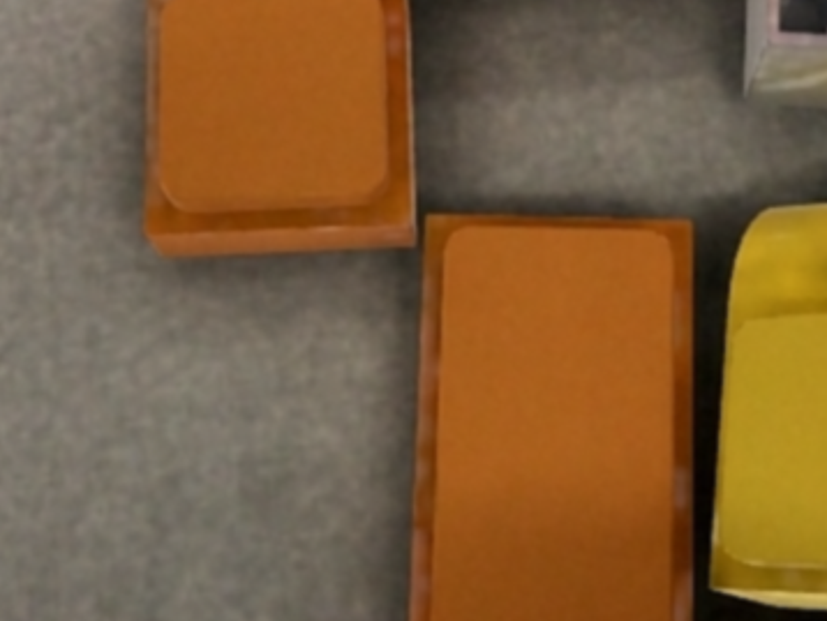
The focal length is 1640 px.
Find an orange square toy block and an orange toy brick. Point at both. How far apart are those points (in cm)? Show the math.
Orange square toy block: pixel (273, 167), depth ≈ 19.2 cm
Orange toy brick: pixel (576, 608), depth ≈ 17.9 cm
Difference in the image plane ≈ 6.0 cm
Depth difference = 19.2 - 17.9 = 1.3 cm
Distance = √(difference in the image plane² + depth difference²) = √(6.0² + 1.3²) = 6.1 cm
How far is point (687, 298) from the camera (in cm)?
19.3
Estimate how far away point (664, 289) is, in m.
0.188
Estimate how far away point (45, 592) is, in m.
0.194
